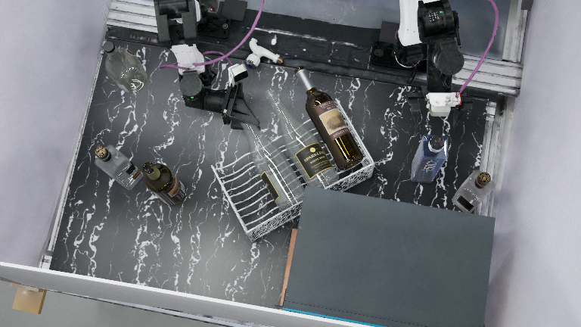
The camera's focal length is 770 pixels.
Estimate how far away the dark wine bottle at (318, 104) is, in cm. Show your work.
Real size ≈ 29.9 cm
Endpoints: (298, 67), (353, 166)
Size in pixels = √((353 - 298)² + (166 - 67)²) = 113 px
Distance from the camera = focal length × real size / size in pixels = 770 × 29.9 / 113 = 203.7 cm
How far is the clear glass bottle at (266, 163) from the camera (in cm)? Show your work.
Real size ≈ 8.0 cm
Endpoints: (256, 170), (283, 154)
Size in pixels = √((283 - 256)² + (170 - 154)²) = 31 px
Distance from the camera = focal length × real size / size in pixels = 770 × 8.0 / 31 = 198.7 cm
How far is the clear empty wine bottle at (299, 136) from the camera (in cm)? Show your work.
Real size ≈ 7.5 cm
Endpoints: (284, 146), (310, 130)
Size in pixels = √((310 - 284)² + (146 - 130)²) = 31 px
Distance from the camera = focal length × real size / size in pixels = 770 × 7.5 / 31 = 186.3 cm
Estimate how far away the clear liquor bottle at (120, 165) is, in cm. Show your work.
Real size ≈ 6.1 cm
Endpoints: (111, 177), (127, 158)
Size in pixels = √((127 - 111)² + (177 - 158)²) = 25 px
Distance from the camera = focal length × real size / size in pixels = 770 × 6.1 / 25 = 187.9 cm
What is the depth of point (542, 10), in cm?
202.8
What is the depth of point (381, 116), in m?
2.138
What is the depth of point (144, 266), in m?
2.074
